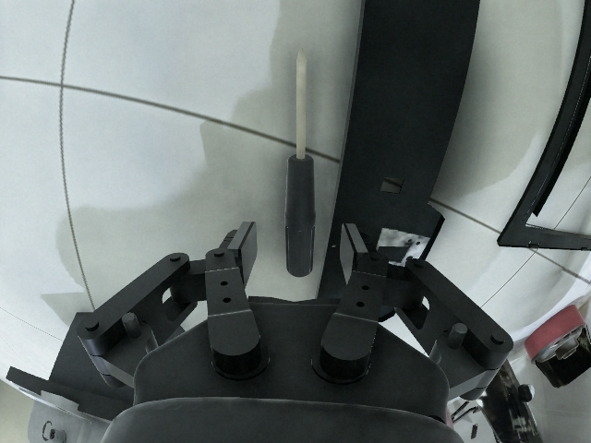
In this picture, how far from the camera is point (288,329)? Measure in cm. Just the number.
7.5

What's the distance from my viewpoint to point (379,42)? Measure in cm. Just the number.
10.7

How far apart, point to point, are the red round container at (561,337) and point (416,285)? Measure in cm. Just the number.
48.7

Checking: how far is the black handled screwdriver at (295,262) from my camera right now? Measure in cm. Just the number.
16.9

